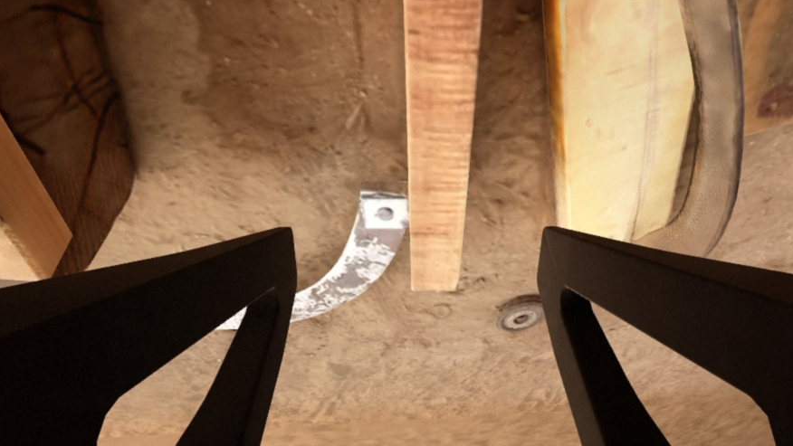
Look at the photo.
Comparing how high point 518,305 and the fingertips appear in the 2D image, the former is lower.
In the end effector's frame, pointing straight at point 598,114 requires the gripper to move down.
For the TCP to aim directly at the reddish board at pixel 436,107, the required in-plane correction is 1.0 cm right and 1.0 cm up.
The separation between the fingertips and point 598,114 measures 22.8 cm.
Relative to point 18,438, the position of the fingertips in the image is higher.
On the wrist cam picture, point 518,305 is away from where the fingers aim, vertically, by 24.6 cm down.
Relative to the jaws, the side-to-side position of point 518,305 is 11.5 cm right.
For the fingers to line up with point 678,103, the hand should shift 17.0 cm right.
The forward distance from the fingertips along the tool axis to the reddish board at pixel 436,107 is 9.7 cm.
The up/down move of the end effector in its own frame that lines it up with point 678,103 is 1.2 cm down.
